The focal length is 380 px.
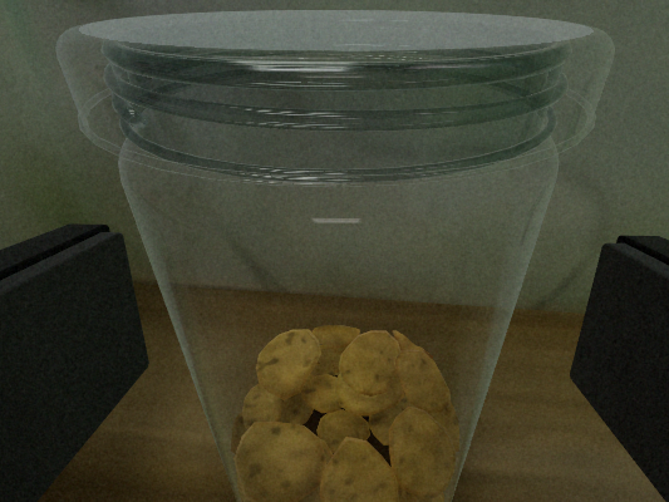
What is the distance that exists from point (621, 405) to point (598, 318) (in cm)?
1.3

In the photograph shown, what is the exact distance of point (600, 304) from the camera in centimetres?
6.1

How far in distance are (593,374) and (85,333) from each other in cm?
8.0

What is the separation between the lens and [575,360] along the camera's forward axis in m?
0.07

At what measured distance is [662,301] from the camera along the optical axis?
4.8 cm

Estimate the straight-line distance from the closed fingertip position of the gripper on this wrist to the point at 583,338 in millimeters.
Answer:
40

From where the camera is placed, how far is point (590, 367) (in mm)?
63

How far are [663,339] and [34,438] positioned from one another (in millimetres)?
80

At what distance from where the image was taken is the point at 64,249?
57 mm

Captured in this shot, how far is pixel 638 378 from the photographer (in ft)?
0.17

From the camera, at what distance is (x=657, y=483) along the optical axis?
4.8cm

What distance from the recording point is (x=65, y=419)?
0.05 m

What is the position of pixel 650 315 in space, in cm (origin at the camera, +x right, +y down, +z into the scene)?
(4.3, 0.9, 5.0)

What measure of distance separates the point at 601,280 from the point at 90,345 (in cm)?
8.0

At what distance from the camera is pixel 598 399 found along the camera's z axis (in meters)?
0.06

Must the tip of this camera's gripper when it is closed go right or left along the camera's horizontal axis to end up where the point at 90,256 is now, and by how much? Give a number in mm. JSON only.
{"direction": "left", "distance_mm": 40}

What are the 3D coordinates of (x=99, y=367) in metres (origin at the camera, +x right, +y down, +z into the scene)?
(-0.036, 0.018, 0.061)

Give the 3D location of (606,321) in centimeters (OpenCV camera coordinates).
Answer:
(4.3, 1.1, 5.9)

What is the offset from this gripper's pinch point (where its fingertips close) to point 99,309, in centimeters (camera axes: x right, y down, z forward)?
(-4.0, -0.1, -0.7)
